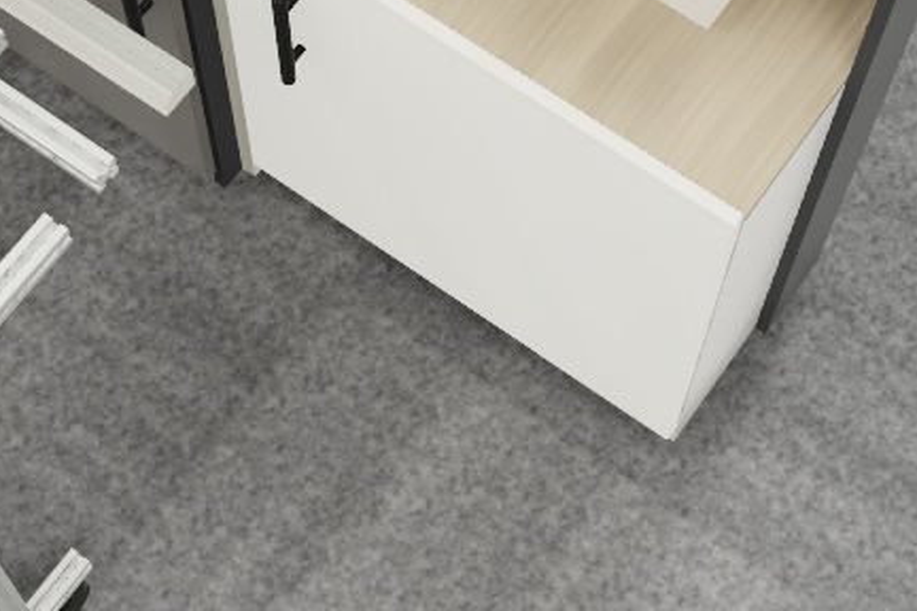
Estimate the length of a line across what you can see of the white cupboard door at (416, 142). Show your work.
Physical size ≈ 45.6 cm
Edges: (229, 23), (706, 327)
Size in pixels = √((706 - 229)² + (327 - 23)²) = 566 px
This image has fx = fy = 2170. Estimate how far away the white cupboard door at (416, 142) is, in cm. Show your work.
Depth = focal length × physical size / size in pixels = 2170 × 45.6 / 566 = 174.8 cm
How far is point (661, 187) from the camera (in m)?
1.50
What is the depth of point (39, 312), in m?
1.96
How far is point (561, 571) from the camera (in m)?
1.87
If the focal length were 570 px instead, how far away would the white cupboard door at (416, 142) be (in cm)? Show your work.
Depth = focal length × physical size / size in pixels = 570 × 45.6 / 566 = 45.9 cm
